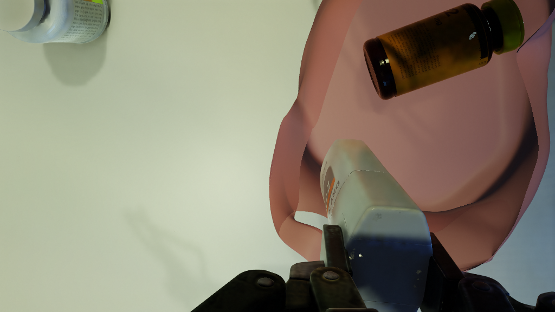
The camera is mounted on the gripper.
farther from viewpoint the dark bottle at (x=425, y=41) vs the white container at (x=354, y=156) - the dark bottle
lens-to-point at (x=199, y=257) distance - 424 millimeters
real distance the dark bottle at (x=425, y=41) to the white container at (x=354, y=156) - 151 millimeters
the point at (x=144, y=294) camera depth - 438 millimeters
